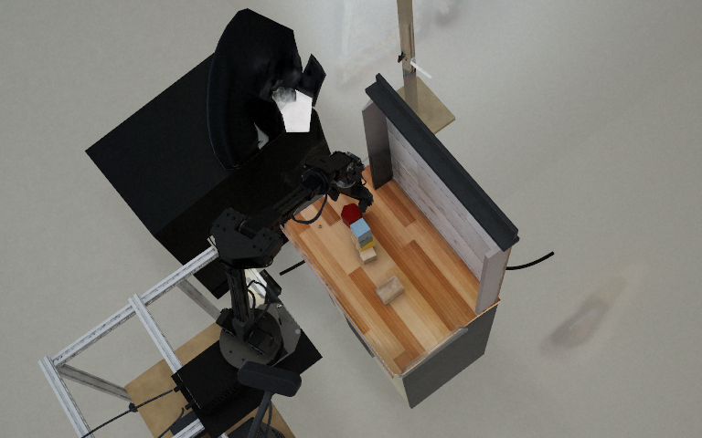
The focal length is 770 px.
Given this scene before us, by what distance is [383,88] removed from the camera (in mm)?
1253

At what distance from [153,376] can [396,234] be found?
75.2 centimetres

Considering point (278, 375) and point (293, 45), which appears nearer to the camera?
point (278, 375)

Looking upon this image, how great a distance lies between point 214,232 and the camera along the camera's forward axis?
45.01 inches

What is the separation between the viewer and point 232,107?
5.614 feet

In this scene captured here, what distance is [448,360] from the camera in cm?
170.8

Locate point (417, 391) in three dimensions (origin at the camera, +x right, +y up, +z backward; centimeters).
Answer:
(15.4, -40.1, -178.7)

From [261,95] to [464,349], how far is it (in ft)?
2.387

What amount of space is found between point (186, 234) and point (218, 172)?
0.168m

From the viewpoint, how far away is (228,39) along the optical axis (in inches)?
70.54

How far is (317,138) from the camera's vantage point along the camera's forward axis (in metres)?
1.842

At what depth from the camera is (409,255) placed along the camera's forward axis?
1.551 meters

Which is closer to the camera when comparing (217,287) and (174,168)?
(174,168)

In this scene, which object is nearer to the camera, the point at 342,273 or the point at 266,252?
the point at 266,252

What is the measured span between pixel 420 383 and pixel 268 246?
2.397 feet

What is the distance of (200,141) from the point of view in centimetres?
172.3

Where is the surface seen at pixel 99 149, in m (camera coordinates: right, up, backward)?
(-0.569, 0.158, -1.744)
